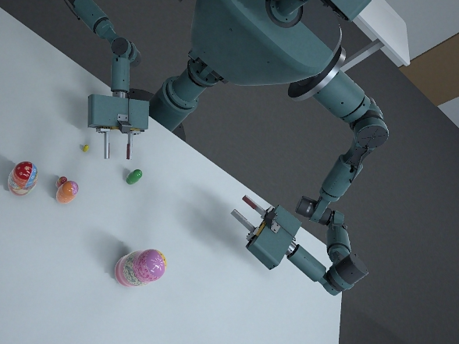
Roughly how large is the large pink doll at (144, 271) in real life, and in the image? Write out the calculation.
True span ≈ 8.1 cm
Opposite edges: (144, 249), (144, 285)
Apparent span = 285 - 249 = 36 px
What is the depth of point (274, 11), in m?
0.674
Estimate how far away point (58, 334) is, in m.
0.673
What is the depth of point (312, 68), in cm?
70.6
